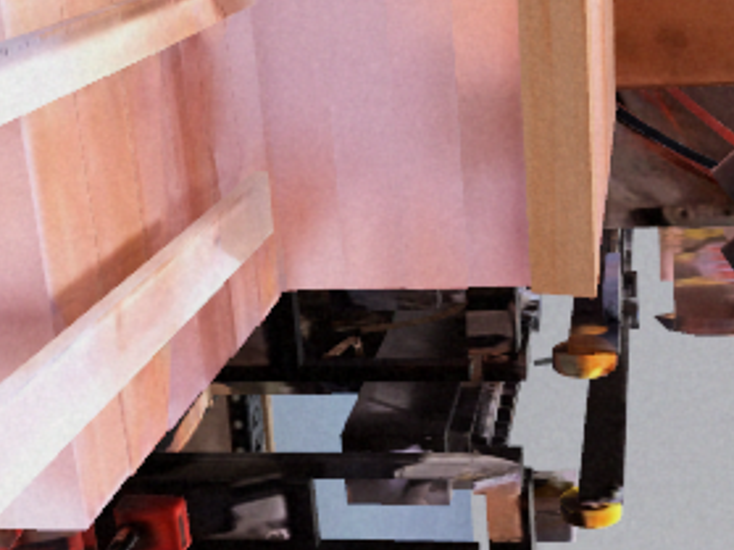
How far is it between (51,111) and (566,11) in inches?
10.15

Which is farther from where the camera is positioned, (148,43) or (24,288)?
(148,43)

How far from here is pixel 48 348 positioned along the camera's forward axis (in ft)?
1.315

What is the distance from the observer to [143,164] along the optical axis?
0.487 meters

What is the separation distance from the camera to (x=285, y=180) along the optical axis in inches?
25.47

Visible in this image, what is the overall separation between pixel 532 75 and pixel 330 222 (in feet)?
0.371

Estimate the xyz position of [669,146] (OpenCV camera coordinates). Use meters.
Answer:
(0.216, -0.092, 1.035)

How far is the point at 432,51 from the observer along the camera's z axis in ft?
2.020

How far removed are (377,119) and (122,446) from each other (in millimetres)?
224

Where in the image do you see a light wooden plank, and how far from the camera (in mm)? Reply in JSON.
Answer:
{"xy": [561, 140], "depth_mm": 613}

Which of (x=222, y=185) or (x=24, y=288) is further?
(x=222, y=185)

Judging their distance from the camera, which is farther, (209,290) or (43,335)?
(209,290)

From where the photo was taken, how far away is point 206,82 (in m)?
0.558

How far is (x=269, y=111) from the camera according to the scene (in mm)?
639

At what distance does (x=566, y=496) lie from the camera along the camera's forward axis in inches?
46.83

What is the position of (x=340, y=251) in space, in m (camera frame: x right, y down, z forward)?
(-0.012, -0.011, 0.653)

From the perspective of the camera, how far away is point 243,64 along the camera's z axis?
0.609 meters

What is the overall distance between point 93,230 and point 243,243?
139 millimetres
